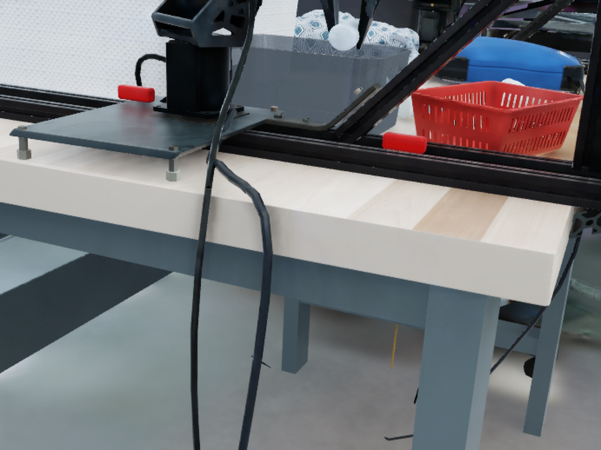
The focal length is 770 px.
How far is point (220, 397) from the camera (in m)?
1.85
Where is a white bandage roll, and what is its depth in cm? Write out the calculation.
Position in the image: (349, 38)
Opposite edges: (328, 34), (359, 34)
Apparent size = 359 - 328 = 31 px
Physical size ~ 3.1 cm
Distance = focal length * physical size / apparent size = 770 * 3.1 / 31 = 77.0 cm
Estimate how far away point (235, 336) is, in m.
2.16
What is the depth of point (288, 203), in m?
0.56
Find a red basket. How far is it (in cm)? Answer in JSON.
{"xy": [564, 111], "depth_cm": 74.6}
